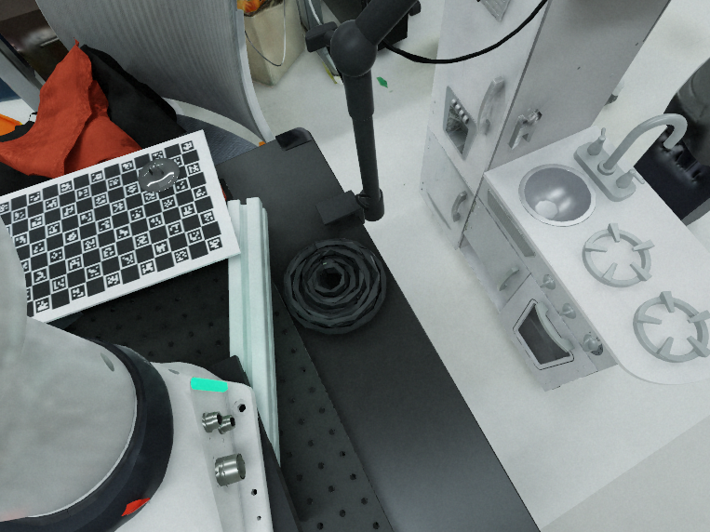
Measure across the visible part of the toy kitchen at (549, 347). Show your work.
True size ≈ 24.9 cm
Opposite edges: (513, 295), (572, 381)
Size in the image = √((572 − 513)² + (381 − 295)²) = 104 px
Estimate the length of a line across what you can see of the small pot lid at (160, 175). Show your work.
True size ≈ 5.4 cm
Opposite edges: (138, 175), (179, 175)
Size in the image = 179 − 138 = 41 px
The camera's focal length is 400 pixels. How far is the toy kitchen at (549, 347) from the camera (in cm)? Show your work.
Depth = focal length × true size / size in the image = 400 × 24.9 / 104 = 95.8 cm
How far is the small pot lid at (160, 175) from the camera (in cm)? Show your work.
Depth = focal length × true size / size in the image = 400 × 5.4 / 41 = 52.7 cm
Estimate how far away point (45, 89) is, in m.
0.691
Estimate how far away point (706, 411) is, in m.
1.151
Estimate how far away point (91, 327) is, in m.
0.483
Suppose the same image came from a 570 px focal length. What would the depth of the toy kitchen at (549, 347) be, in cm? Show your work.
Depth = focal length × true size / size in the image = 570 × 24.9 / 104 = 136.5 cm
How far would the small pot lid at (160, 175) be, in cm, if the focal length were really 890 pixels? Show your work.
Depth = focal length × true size / size in the image = 890 × 5.4 / 41 = 117.2 cm
